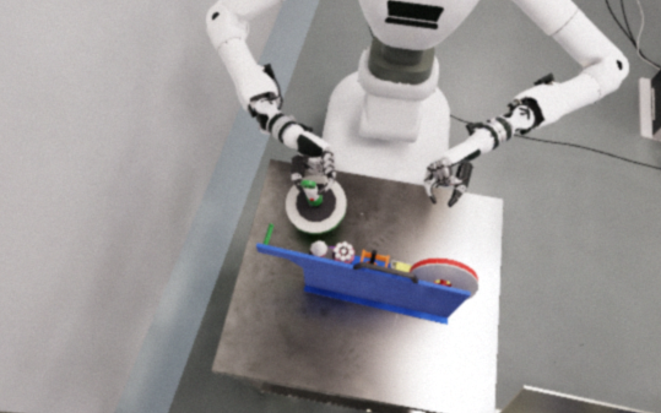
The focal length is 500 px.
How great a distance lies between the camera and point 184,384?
174.5 centimetres

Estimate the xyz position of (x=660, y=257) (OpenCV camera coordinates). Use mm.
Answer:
(1341, 209, 1960)

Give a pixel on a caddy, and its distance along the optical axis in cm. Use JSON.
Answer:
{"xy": [391, 291], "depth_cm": 101.7}

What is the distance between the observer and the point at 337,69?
2.361 meters

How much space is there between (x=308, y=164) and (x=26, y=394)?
34.09 inches

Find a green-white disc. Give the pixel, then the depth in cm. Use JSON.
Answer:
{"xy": [340, 201], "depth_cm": 114.4}

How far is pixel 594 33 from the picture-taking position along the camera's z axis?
1.082m

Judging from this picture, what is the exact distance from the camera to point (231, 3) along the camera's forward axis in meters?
1.187

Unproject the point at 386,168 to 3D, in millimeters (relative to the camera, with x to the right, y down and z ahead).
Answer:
(205, -136, 1776)

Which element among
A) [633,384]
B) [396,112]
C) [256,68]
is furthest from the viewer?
[633,384]

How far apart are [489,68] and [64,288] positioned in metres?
2.018

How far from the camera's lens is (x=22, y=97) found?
0.975 metres

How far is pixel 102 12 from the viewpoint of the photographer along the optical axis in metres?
1.151

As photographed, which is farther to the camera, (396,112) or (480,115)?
(480,115)

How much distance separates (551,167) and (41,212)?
6.274 feet

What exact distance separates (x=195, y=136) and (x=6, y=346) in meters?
0.948

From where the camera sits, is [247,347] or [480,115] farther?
[480,115]

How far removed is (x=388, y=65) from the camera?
1445 mm

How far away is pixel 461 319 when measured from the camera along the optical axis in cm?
110.1
